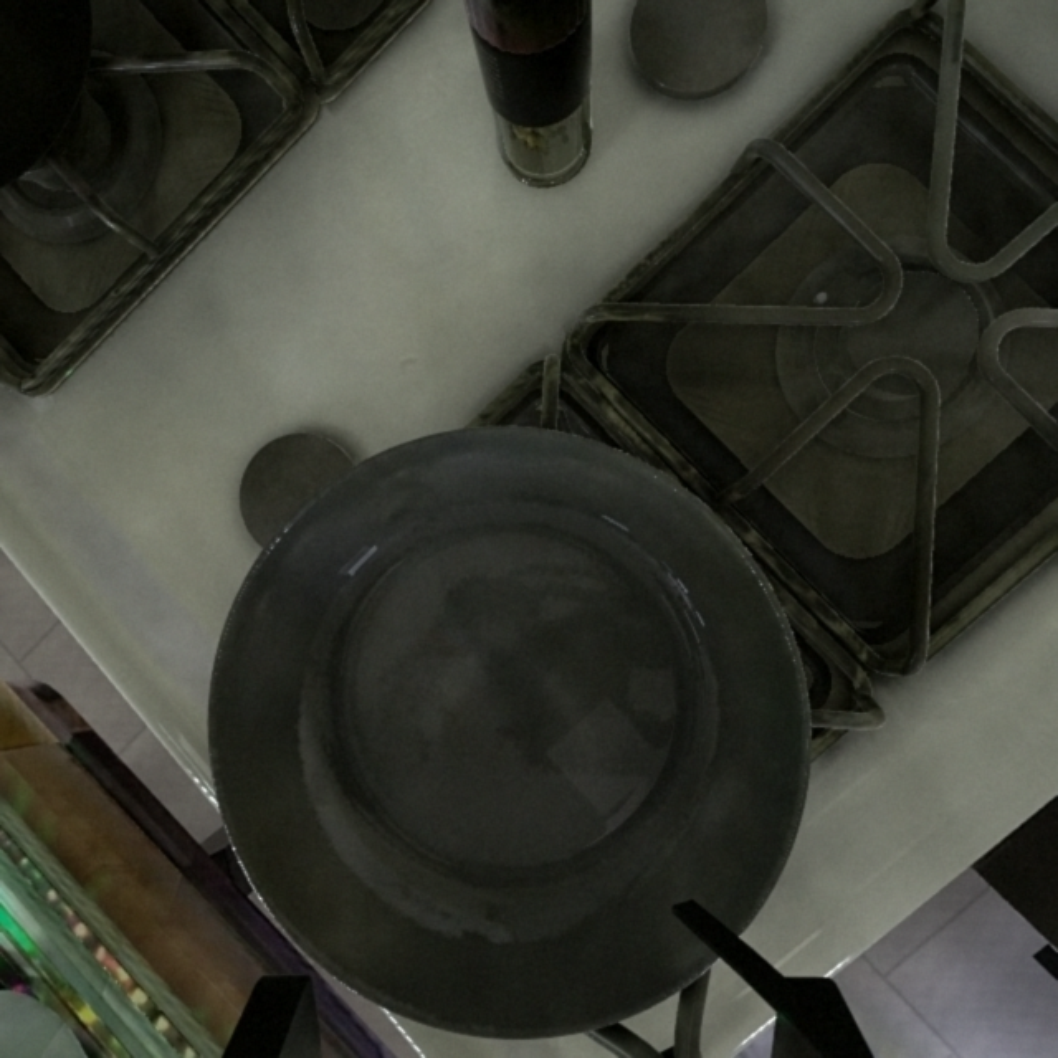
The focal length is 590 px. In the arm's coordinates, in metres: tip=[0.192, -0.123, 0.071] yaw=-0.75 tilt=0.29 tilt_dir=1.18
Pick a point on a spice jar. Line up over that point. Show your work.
Spice jar: pixel (549, 129)
Going straight down, the gripper lands at: (573, 707)
Offset right in the picture ≈ -0.010 m
Offset up in the picture ≈ 0.237 m
Picture right, in the arm's axes = (cos(yaw), sin(yaw)) = (cos(-0.75), sin(-0.75)) = (0.732, -0.682)
Picture up, in the arm's axes = (-sin(yaw), cos(yaw)) = (0.682, 0.732)
Move = offset right × picture right + offset up × picture up = -0.010 × (0.732, -0.682) + 0.237 × (0.682, 0.732) = (0.154, 0.180) m
Goal = tip + move = (0.192, -0.123) + (0.154, 0.180) = (0.346, 0.057) m
Length of the move = √(0.154² + 0.180²) = 0.237 m
Lined up before moving (within 0.02 m)? 0.237 ≥ 0.02, so no
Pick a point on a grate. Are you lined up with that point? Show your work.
Grate: pixel (996, 81)
Going straight down, the gripper lands at: (573, 707)
Offset right in the picture ≈ 0.181 m
Offset up in the picture ≈ 0.265 m
Picture right, in the arm's axes = (cos(yaw), sin(yaw)) = (cos(-0.75), sin(-0.75)) = (0.732, -0.682)
Picture up, in the arm's axes = (-sin(yaw), cos(yaw)) = (0.682, 0.732)
Move = offset right × picture right + offset up × picture up = 0.181 × (0.732, -0.682) + 0.265 × (0.682, 0.732) = (0.313, 0.071) m
Goal = tip + move = (0.192, -0.123) + (0.313, 0.071) = (0.505, -0.052) m
Length of the move = √(0.313² + 0.071²) = 0.321 m
Lined up (within 0.02 m)? 0.321 ≥ 0.02, so no
